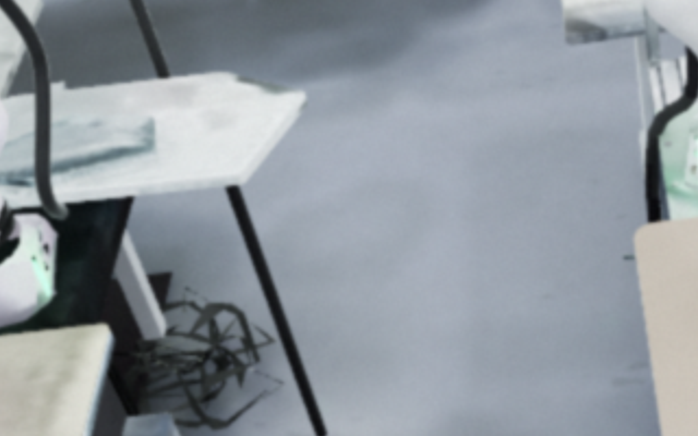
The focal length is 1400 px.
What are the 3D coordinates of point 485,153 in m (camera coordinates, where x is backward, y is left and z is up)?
(-3.341, -0.326, 0.154)

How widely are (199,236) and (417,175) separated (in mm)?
539

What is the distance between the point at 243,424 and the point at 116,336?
0.437 m

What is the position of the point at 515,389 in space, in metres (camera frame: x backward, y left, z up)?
(-2.759, -0.332, -0.340)

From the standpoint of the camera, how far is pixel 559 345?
9.255 feet

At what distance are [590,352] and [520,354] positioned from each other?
0.465 ft

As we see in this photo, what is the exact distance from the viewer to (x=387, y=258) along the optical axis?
3.137 metres

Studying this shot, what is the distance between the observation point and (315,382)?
2.895 meters

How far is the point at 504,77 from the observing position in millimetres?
3555

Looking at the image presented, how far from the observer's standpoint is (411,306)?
9.852ft

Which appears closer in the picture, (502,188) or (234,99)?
(234,99)

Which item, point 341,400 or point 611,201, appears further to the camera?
point 611,201

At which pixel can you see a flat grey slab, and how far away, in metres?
(73, 155), 2.105 metres

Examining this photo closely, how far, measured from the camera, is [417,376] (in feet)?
9.332

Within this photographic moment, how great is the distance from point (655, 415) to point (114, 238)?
108.5cm

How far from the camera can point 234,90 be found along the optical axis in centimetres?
217.0

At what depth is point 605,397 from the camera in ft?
8.827

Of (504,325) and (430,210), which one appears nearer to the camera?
(504,325)
